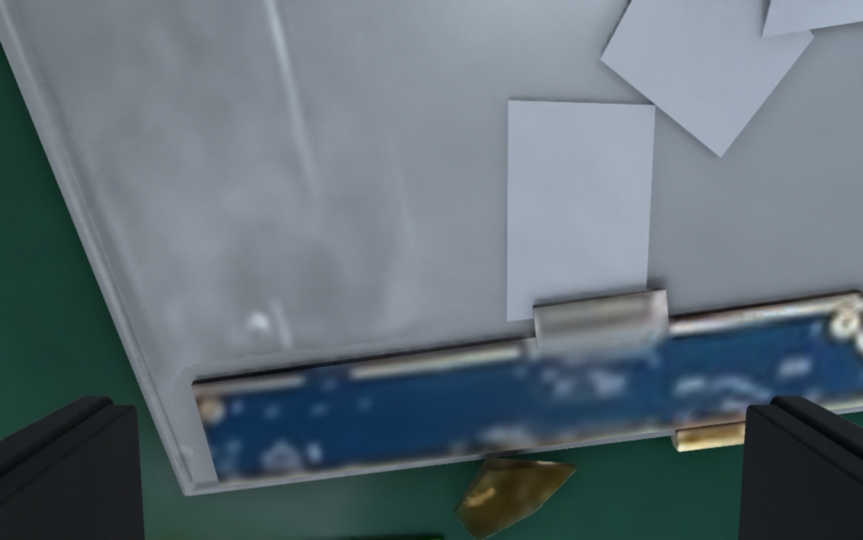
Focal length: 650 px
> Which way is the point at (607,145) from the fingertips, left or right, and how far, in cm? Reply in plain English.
About 4.2 centimetres right, I think.
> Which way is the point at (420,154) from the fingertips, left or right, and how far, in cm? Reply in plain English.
About 0.4 centimetres left, I think.
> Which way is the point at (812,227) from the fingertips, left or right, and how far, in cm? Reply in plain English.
About 9.8 centimetres right, I think.
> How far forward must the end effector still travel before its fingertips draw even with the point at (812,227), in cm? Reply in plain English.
About 9.4 centimetres, forward only.
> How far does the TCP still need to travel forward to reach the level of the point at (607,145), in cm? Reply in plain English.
Something like 8.7 centimetres.
